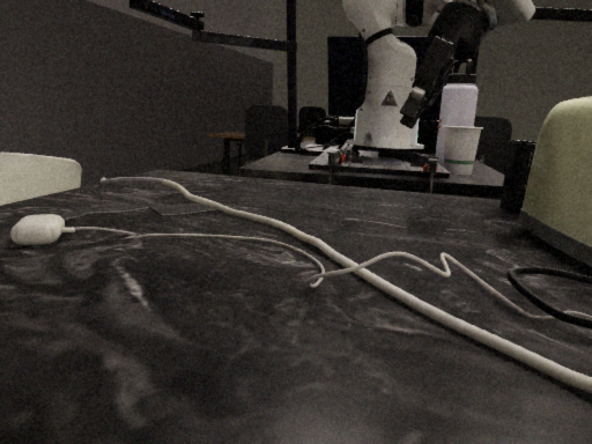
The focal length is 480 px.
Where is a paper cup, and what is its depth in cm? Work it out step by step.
Pixel: (467, 140)
Edges: (463, 126), (463, 174)
Size in the image = 174 - 126 = 48 px
Real size ≈ 11.0 cm
Depth = focal length * real size / size in the image = 480 * 11.0 / 48 = 110.0 cm
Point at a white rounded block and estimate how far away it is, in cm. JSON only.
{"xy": [24, 229], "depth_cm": 46.8}
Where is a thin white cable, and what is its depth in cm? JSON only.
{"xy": [383, 256], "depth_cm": 33.3}
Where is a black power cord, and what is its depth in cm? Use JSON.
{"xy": [563, 274], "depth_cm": 42.5}
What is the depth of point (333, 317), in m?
0.350
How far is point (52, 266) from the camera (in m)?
0.423
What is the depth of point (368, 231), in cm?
59.9
